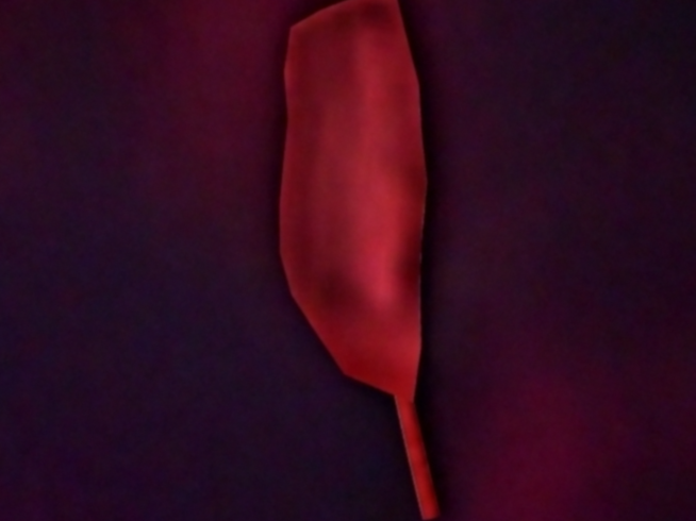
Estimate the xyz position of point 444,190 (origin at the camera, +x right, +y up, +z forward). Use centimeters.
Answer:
(1.1, 0.8, 16.5)

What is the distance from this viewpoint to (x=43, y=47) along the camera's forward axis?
169 mm

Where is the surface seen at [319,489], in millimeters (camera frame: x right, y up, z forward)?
(-3, -26, 166)

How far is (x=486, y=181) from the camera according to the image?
16.5cm

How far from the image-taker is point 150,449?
0.551 ft

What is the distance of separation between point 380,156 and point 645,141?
1.17 inches

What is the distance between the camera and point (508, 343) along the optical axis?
164mm

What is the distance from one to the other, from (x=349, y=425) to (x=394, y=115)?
3.6cm

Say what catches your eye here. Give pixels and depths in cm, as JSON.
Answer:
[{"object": "small red fabric scrap", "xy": [375, 89], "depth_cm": 16.3}]

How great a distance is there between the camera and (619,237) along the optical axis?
6.43 inches

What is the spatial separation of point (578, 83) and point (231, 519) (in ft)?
0.21

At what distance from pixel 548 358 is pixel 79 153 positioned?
0.06 m

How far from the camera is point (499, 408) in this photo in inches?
6.48

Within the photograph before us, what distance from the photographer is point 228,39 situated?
0.17 meters

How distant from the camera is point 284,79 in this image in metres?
0.17
